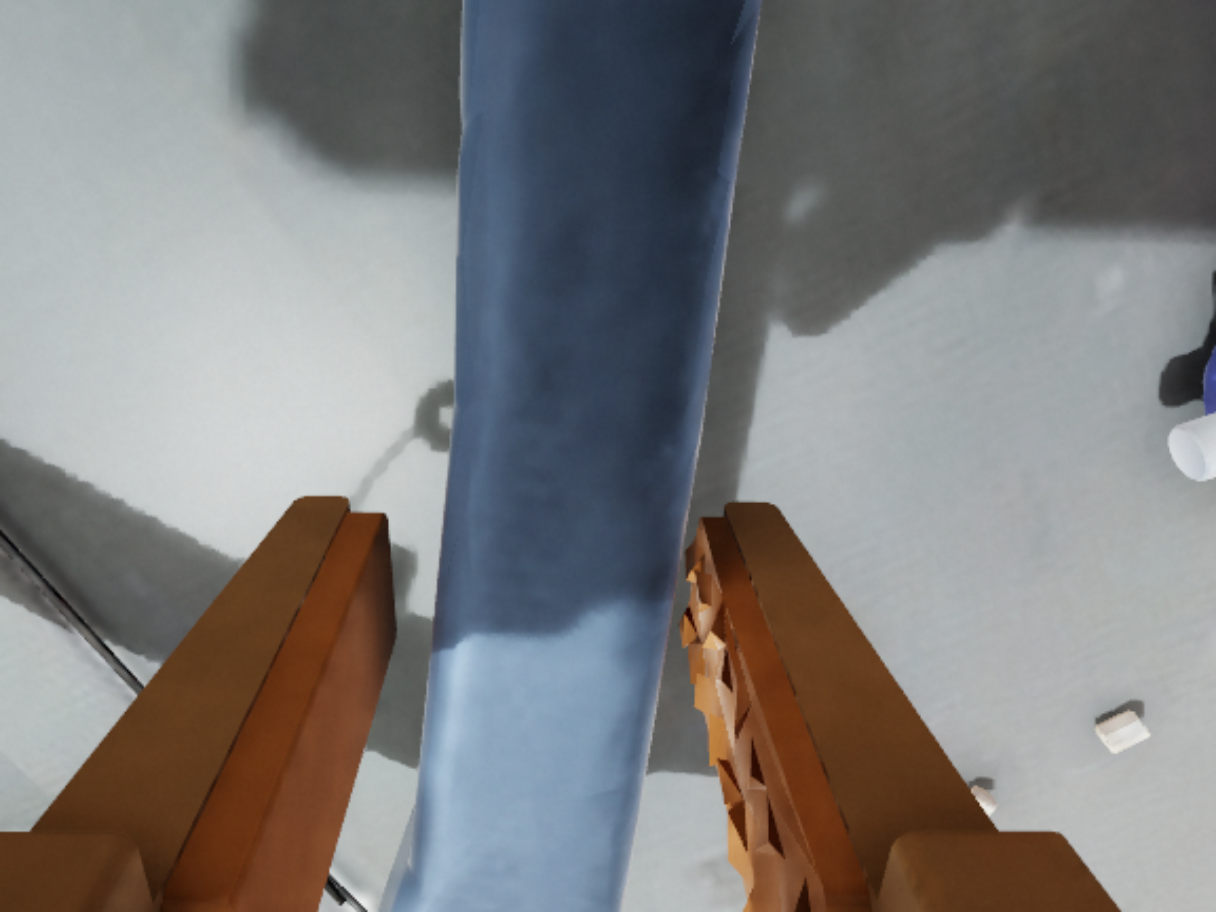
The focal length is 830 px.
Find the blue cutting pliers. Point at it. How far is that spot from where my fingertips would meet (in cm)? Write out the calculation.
Where the fingertips would meet: pixel (537, 575), depth ≈ 6.8 cm
Blue cutting pliers: pixel (596, 533), depth ≈ 5.5 cm
Forward = object depth - fingertip depth = 5.5 - 6.8 = -1.3 cm
Right of the fingertips ≈ 0.5 cm
Down from the fingertips ≈ -0.5 cm
Total distance = sqrt(forward^2 + right^2 + down^2) = sqrt((-1.3)^2 + 0.5^2 + (-0.5)^2) = 1.5 cm
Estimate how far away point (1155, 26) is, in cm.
8.9
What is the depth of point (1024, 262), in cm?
9.9
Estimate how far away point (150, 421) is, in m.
0.104
